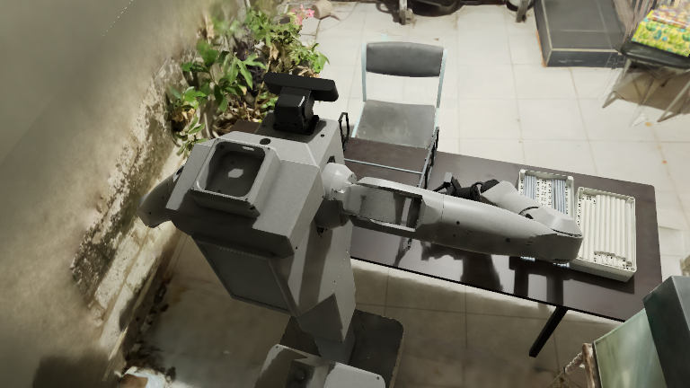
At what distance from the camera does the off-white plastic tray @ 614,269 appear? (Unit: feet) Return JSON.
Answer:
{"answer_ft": 4.8}
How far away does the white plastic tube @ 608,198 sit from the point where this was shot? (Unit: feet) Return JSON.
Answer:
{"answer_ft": 5.3}
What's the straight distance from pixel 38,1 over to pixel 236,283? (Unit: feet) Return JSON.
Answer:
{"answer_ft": 4.5}
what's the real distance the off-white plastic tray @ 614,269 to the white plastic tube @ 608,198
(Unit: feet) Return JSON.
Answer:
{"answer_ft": 1.0}
